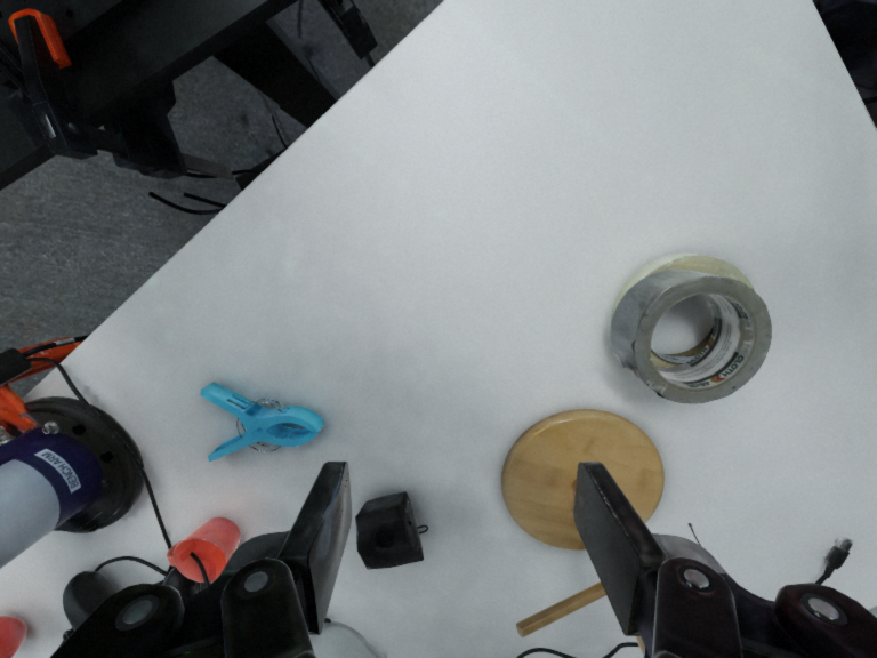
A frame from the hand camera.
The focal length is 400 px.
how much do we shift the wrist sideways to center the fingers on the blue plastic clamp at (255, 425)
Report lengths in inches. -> 7 inches left
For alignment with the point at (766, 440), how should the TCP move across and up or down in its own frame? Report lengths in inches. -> 13 inches right; 5 inches down
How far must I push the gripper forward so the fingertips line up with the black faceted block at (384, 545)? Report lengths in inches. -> 8 inches
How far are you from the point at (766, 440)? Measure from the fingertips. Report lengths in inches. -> 17 inches
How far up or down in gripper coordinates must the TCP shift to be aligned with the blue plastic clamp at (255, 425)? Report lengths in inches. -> 5 inches down
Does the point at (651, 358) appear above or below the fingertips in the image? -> above
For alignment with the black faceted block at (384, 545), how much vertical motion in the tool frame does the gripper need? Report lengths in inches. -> 9 inches down
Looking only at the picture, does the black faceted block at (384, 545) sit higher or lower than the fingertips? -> lower
